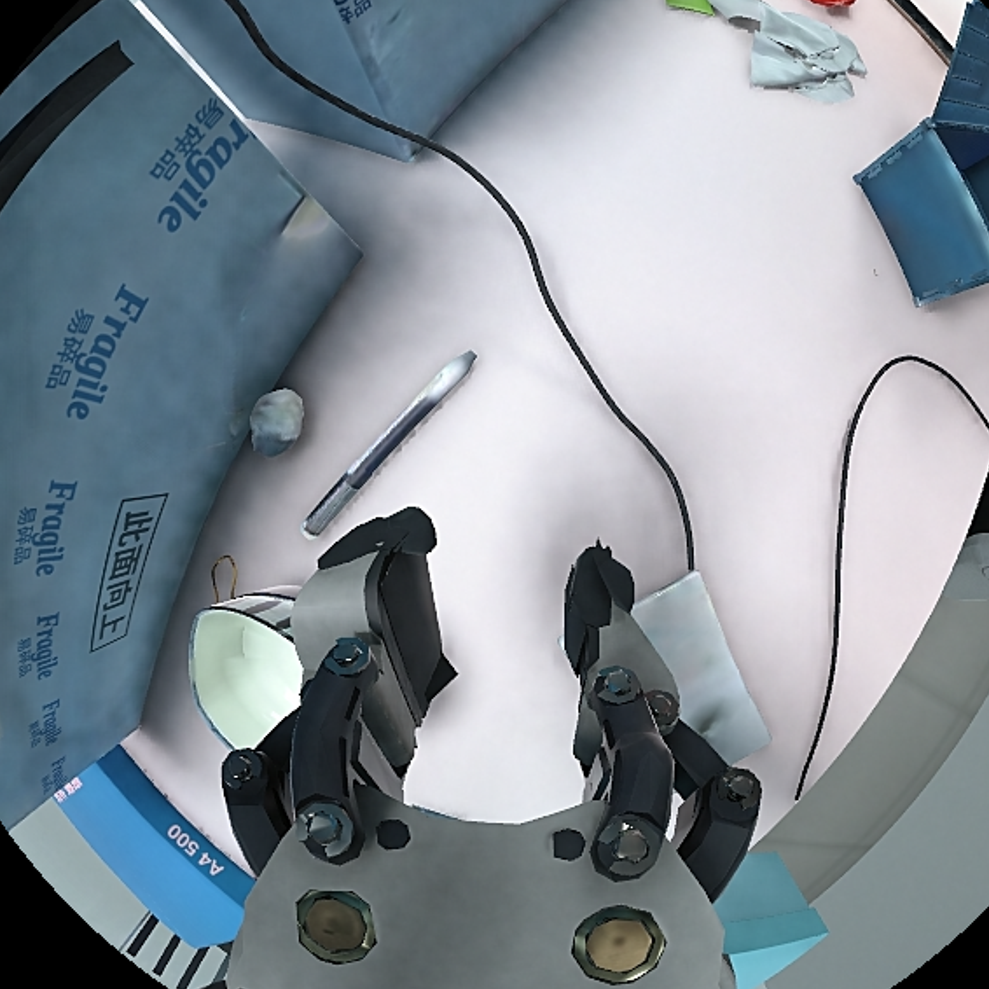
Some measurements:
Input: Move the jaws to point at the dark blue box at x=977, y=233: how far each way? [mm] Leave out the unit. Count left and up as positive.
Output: -281, 139
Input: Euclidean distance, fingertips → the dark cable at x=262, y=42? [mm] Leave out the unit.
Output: 201
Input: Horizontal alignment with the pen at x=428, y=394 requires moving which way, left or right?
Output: left
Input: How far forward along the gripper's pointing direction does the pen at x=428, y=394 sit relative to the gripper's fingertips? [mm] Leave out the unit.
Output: 116
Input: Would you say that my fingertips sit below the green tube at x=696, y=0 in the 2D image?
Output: yes
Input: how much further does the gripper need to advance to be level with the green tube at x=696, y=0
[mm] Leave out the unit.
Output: 277
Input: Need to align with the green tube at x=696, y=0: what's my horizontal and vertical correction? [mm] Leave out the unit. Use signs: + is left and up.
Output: -148, 322
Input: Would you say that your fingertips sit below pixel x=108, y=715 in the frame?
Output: no
